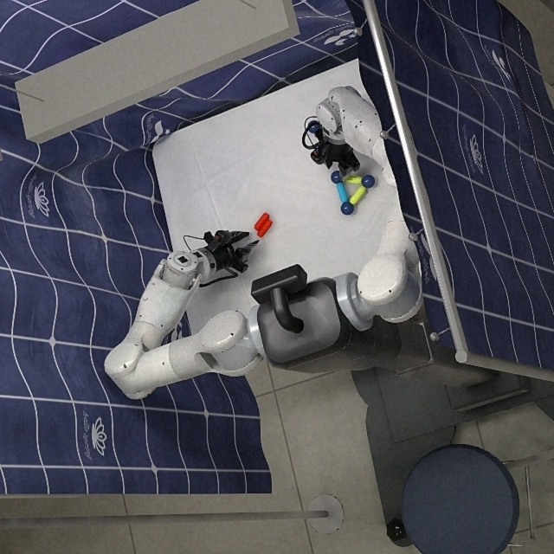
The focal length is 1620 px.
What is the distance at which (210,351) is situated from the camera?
3.628 meters

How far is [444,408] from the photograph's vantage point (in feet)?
15.227

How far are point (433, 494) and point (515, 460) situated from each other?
272mm

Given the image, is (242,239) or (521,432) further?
(521,432)

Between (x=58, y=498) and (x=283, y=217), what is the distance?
1566 mm

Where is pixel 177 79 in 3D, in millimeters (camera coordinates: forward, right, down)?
(2664, -164, -325)

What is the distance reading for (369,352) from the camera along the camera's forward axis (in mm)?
3619

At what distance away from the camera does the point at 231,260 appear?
4077mm

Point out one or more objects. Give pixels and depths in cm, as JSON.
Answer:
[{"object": "stool", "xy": [465, 496], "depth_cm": 415.3}]

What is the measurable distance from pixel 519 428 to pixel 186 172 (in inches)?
47.20

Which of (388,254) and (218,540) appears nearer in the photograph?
(388,254)

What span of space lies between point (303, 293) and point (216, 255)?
56.9 cm

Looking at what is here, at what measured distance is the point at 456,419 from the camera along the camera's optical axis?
462.0 centimetres

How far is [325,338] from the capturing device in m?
3.486

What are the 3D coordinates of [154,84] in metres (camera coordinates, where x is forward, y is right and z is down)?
(2.665, -0.201, -0.317)

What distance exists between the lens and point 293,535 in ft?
15.970

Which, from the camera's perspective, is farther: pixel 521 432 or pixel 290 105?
pixel 521 432

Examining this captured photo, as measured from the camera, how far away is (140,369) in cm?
374.0
